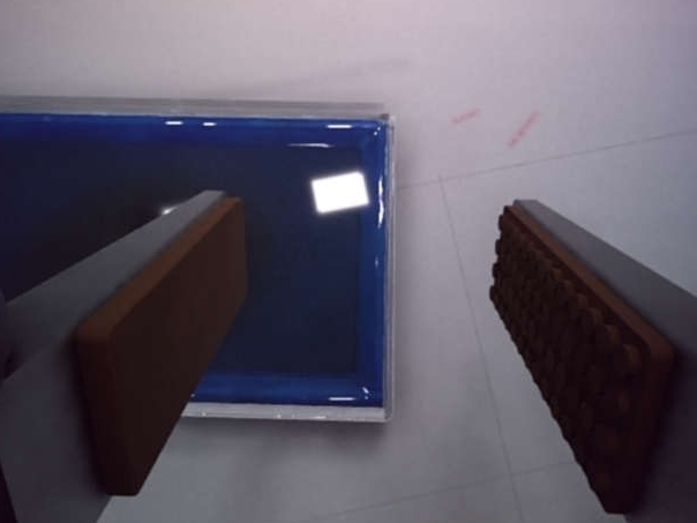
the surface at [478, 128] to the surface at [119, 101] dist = 11.7cm
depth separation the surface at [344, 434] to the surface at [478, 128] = 2.2cm
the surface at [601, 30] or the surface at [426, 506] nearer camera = The surface at [426, 506]
